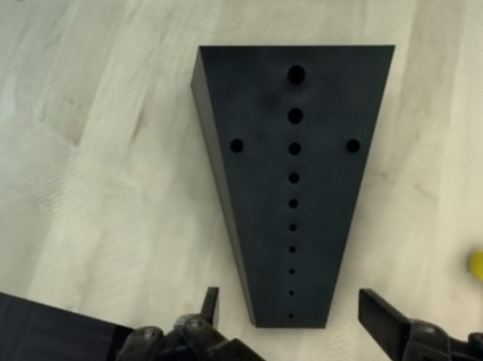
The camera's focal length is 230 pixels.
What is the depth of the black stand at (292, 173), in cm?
15.6
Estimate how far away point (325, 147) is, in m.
0.15
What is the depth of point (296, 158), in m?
0.15
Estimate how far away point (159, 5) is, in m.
0.21
